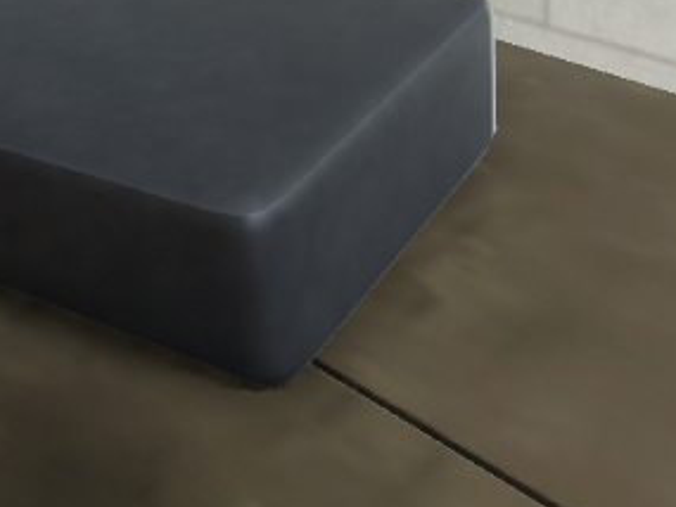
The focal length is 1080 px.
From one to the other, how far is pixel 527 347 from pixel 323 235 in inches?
2.14

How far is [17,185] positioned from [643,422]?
0.480ft

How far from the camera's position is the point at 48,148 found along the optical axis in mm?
240

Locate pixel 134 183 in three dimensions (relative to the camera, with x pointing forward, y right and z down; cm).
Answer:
(22.7, -4.3, -1.5)

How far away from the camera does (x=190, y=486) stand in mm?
224

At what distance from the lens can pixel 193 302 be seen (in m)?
0.235

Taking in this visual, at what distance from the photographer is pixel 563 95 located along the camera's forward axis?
0.336 meters

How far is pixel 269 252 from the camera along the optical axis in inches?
8.64

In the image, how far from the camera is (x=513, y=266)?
27.1 centimetres

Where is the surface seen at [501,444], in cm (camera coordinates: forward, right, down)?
(22.6, 3.4, 3.9)

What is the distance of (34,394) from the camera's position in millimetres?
250

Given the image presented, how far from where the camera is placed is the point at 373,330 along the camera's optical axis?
257 millimetres

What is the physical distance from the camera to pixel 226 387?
0.246m

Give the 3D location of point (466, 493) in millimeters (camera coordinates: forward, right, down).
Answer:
(216, 25, 47)
